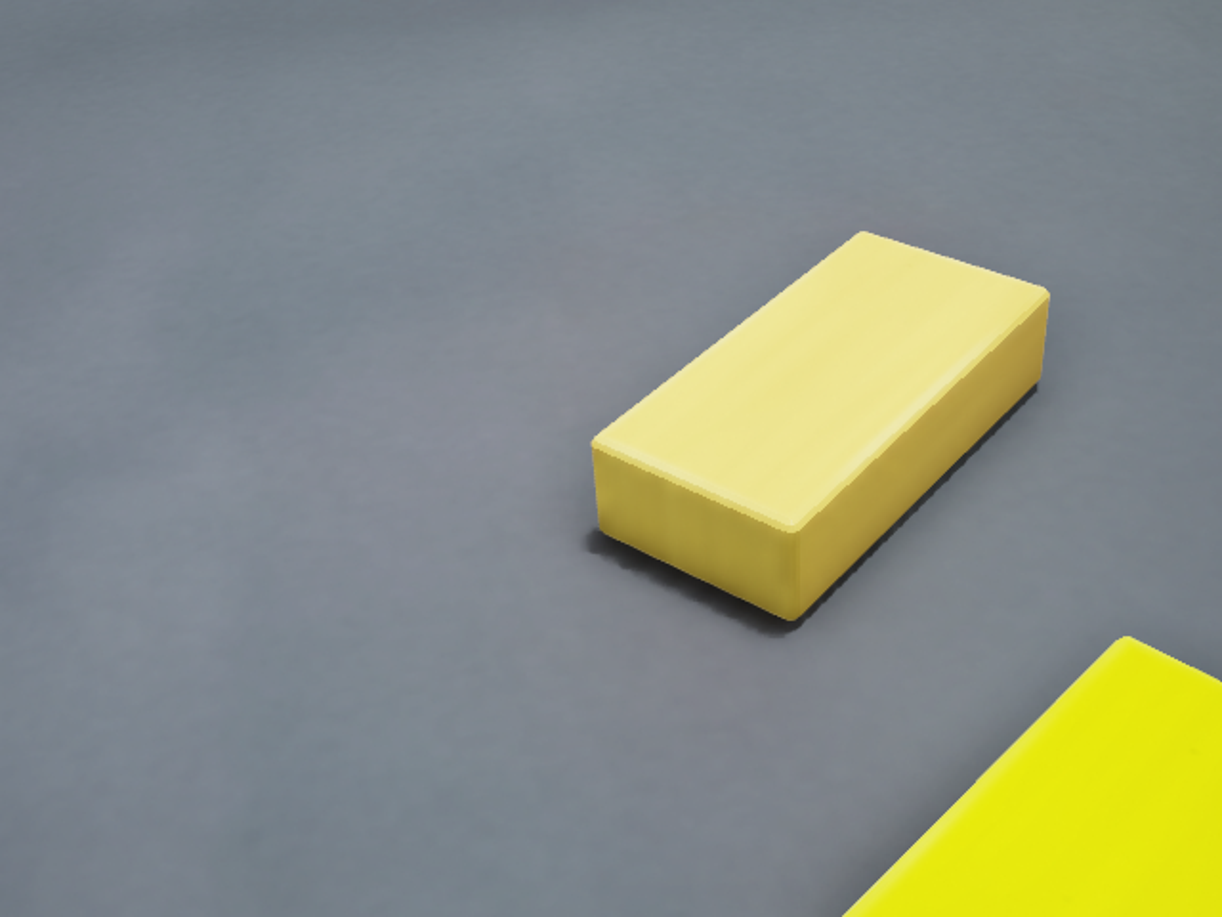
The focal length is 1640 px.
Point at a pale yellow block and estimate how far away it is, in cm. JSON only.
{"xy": [841, 459], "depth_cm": 19.1}
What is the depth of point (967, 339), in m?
0.209
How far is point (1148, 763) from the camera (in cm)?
15.2
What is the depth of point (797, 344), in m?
0.211
